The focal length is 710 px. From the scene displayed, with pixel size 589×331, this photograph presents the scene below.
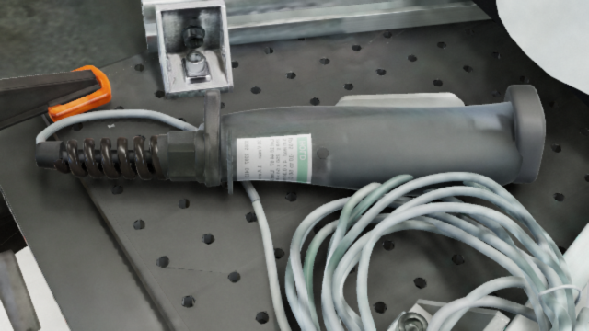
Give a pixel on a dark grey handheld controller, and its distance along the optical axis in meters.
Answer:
(382, 122), 0.355 meters

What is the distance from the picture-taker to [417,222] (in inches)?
13.43

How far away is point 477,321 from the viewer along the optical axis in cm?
30.5

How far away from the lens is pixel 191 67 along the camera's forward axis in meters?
0.405

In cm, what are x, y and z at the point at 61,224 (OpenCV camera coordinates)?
(-12.0, 3.1, 36.3)

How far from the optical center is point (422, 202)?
338 millimetres

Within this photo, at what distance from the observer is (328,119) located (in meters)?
0.357

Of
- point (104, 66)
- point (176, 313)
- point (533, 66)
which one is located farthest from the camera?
point (533, 66)

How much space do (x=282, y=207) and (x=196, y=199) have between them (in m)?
0.044

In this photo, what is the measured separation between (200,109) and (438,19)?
17.1cm

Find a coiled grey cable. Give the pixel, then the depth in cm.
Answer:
(534,282), 28.9 cm

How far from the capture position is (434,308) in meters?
0.323

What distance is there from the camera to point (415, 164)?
0.348 meters

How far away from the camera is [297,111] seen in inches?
14.21

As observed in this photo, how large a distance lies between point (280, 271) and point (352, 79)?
5.58 inches

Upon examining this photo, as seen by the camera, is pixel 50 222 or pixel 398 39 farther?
pixel 398 39

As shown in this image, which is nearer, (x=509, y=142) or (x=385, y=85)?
(x=509, y=142)

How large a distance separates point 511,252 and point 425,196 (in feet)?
0.167

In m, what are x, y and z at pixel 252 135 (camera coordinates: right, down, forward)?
(-0.021, -0.015, 0.353)
